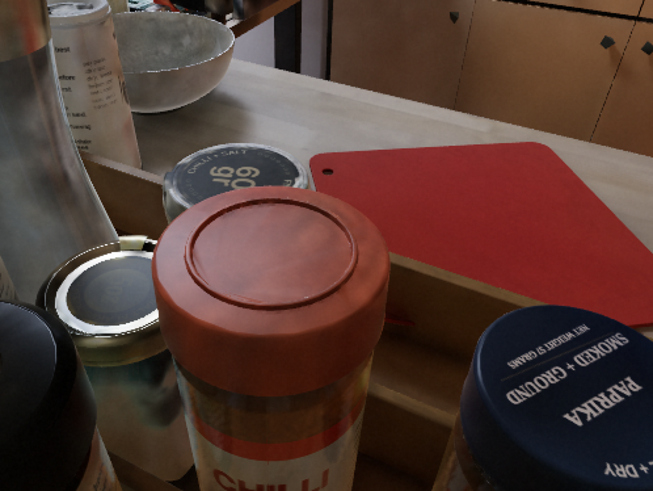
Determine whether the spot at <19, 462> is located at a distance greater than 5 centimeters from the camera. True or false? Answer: true
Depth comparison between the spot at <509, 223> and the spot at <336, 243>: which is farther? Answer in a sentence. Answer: From the camera's viewpoint, the farther of the spot at <509, 223> and the spot at <336, 243> is the spot at <509, 223>.
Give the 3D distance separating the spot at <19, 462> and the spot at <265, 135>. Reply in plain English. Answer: Straight-line distance, the spot at <19, 462> to the spot at <265, 135>: 35.6 centimeters.
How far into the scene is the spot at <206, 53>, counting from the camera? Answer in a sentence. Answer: The distance from the camera to the spot at <206, 53> is 48.2 centimeters.
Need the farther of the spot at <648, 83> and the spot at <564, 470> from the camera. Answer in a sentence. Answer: Of the spot at <648, 83> and the spot at <564, 470>, the more distant from the viewpoint is the spot at <648, 83>.
